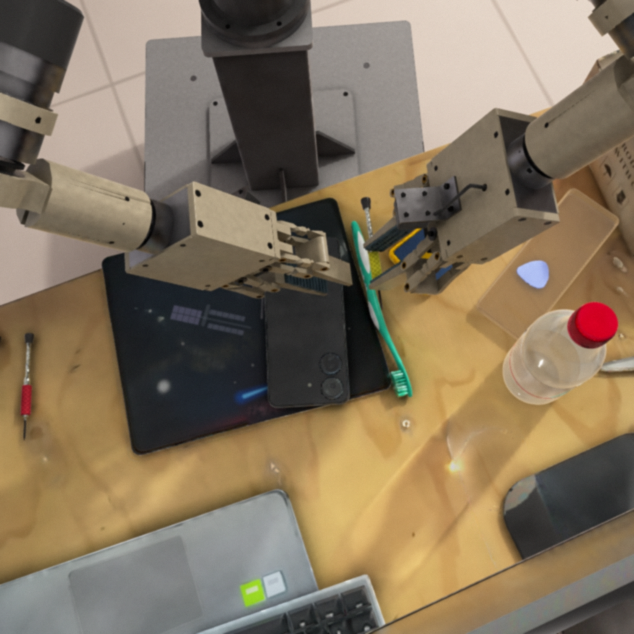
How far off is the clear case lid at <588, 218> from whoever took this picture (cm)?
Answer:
77.6 centimetres
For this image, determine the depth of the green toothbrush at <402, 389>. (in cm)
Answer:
72.3 centimetres
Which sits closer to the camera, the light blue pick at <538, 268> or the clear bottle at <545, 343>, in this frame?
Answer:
The clear bottle
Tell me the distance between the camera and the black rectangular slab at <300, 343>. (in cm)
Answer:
73.8 centimetres
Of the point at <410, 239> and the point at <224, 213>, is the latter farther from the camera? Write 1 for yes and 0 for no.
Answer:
0
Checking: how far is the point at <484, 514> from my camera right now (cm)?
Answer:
69.9 centimetres
